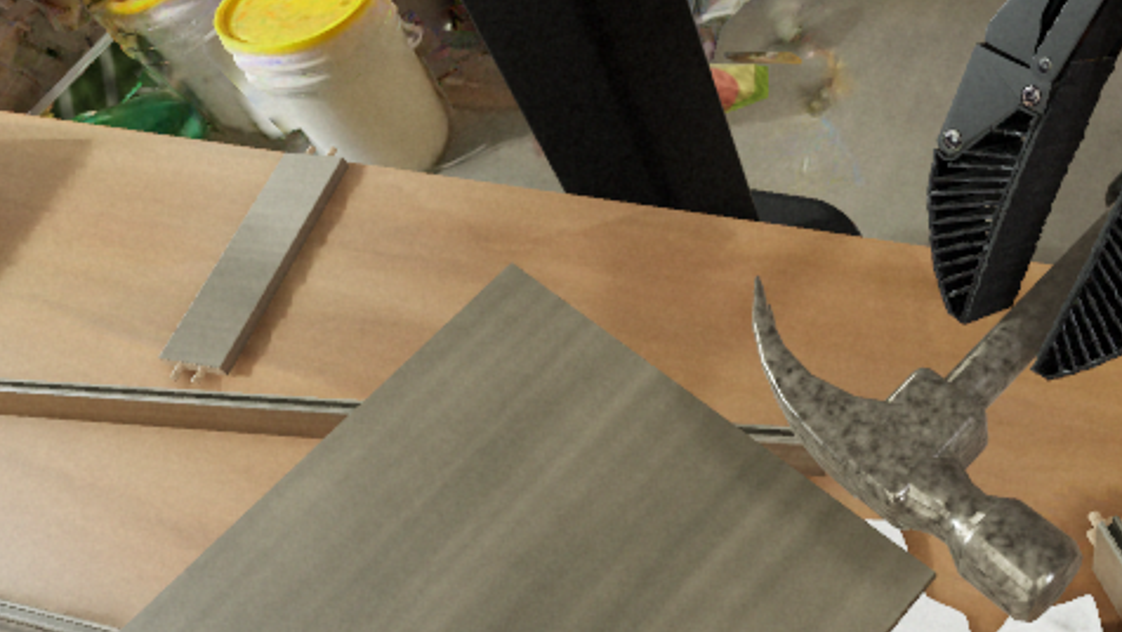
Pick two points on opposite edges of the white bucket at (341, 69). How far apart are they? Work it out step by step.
Physical span ≈ 27.4 cm
Edges: (276, 101), (407, 38)
Span in pixels = √((407 − 276)² + (101 − 38)²) = 145 px
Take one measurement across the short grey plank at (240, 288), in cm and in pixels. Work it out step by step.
Physical span ≈ 20.9 cm
Edges: (190, 370), (323, 155)
Span in pixels = √((323 − 190)² + (370 − 155)²) = 253 px
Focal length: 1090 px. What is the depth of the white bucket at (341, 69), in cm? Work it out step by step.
Distance = focal length × physical span / span in pixels = 1090 × 27.4 / 145 = 206.0 cm
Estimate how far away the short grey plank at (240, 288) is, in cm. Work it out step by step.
Distance = focal length × physical span / span in pixels = 1090 × 20.9 / 253 = 90.0 cm
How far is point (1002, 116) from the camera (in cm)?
27.5
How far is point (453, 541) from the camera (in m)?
0.395
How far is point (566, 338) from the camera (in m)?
0.432
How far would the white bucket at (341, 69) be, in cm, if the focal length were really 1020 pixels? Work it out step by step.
Distance = focal length × physical span / span in pixels = 1020 × 27.4 / 145 = 192.7 cm
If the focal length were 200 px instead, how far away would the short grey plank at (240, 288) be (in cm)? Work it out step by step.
Distance = focal length × physical span / span in pixels = 200 × 20.9 / 253 = 16.5 cm
